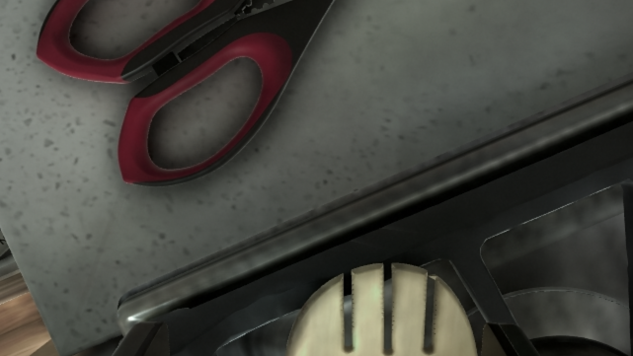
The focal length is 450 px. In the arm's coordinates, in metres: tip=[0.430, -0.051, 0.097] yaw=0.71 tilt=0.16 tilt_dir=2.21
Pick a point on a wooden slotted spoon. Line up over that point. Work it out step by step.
Wooden slotted spoon: pixel (452, 324)
Where the gripper would land: (326, 293)
Gap right in the picture ~ 0.038 m
Gap up in the picture ~ -0.011 m
Picture right, in the arm's axes = (cos(yaw), sin(yaw)) = (cos(0.71), sin(0.71)) = (0.758, 0.652)
Picture up, in the arm's axes = (-sin(yaw), cos(yaw)) = (-0.652, 0.758)
Move = gap right * picture right + gap up * picture up = 0.038 * (0.758, 0.652) + (-0.011) * (-0.652, 0.758) = (0.036, 0.016) m
New position = tip + move = (0.430, -0.051) + (0.036, 0.016) = (0.466, -0.035) m
Distance to move = sqrt(0.036**2 + 0.016**2) = 0.039 m
Already lined up (within 0.02 m)? 0.039 >= 0.02, so no
